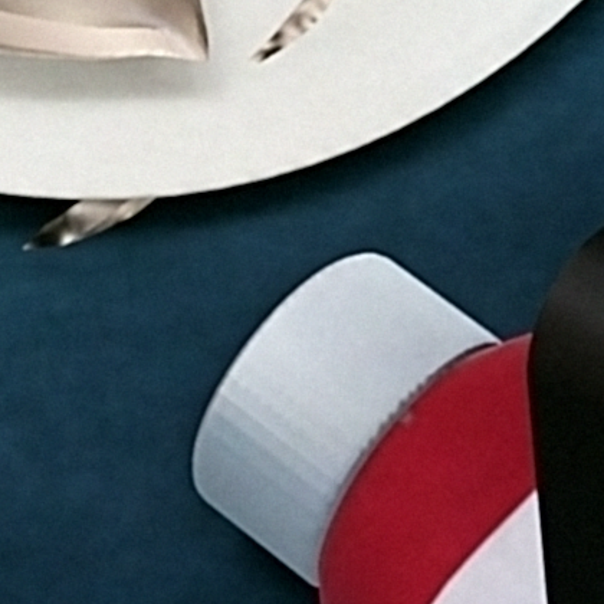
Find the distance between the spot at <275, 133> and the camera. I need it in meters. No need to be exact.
approximately 0.45 m
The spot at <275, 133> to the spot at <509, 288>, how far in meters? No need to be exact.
approximately 0.04 m
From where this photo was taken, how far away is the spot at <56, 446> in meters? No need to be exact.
approximately 0.44 m
